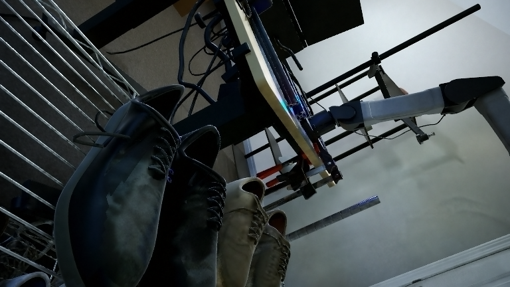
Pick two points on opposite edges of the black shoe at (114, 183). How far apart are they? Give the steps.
Actual span ≈ 9.7 cm
Edges: (73, 173), (163, 195)
Span in pixels = √((163 - 73)² + (195 - 173)²) = 93 px
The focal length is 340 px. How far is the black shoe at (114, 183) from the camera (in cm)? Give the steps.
Depth = focal length × actual span / span in pixels = 340 × 9.7 / 93 = 35.5 cm
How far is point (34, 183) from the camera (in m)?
0.89
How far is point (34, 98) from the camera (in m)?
1.18
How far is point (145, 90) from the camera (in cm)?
174.7
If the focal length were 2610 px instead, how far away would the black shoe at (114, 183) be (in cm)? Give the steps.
Depth = focal length × actual span / span in pixels = 2610 × 9.7 / 93 = 272.2 cm
